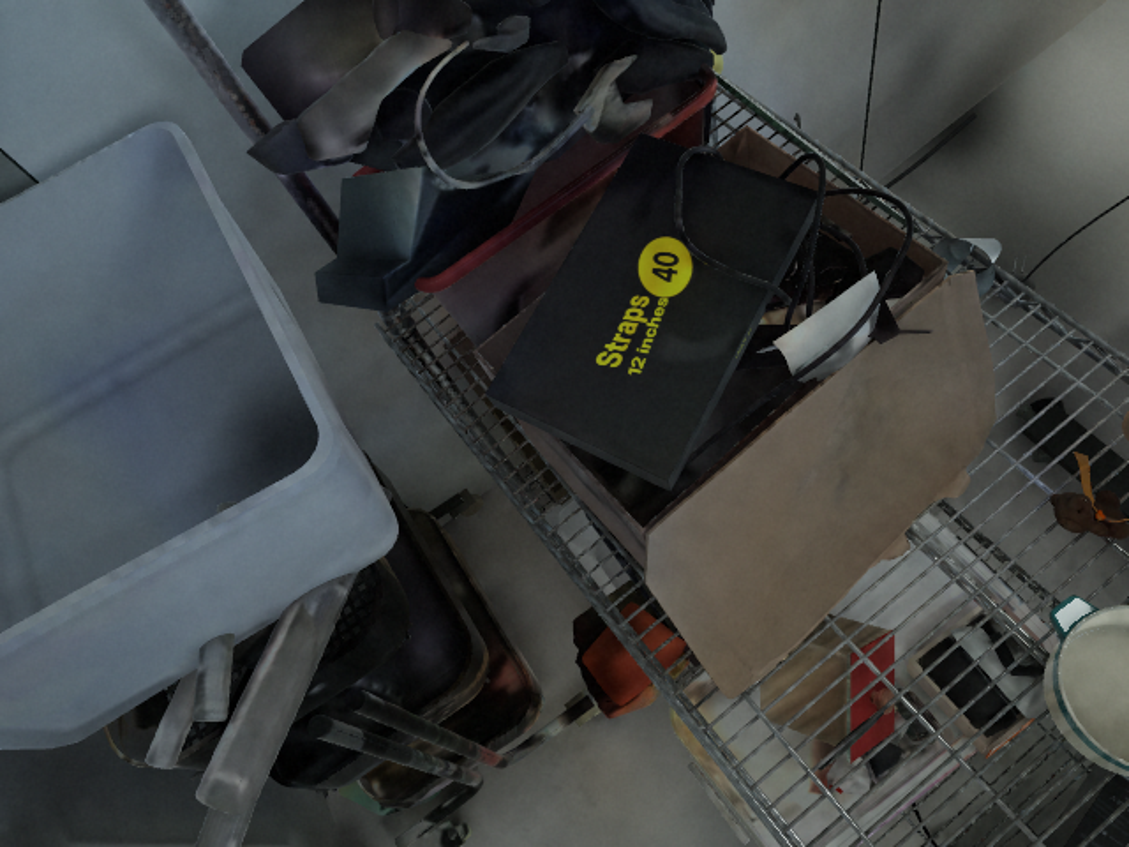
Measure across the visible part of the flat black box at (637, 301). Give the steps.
Real size ≈ 15.9 cm
Edge pixels: (562, 262), (741, 356)
Size in pixels = sqrt((741 - 562)^2 + (356 - 262)^2) = 202 px
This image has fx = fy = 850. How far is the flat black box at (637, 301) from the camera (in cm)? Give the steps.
Distance from the camera = focal length * real size / size in pixels = 850 * 15.9 / 202 = 66.9 cm
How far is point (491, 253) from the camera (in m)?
0.783
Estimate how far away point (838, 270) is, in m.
0.709
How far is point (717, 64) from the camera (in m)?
1.014
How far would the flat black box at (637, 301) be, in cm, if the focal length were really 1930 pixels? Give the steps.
Distance from the camera = focal length * real size / size in pixels = 1930 * 15.9 / 202 = 151.9 cm
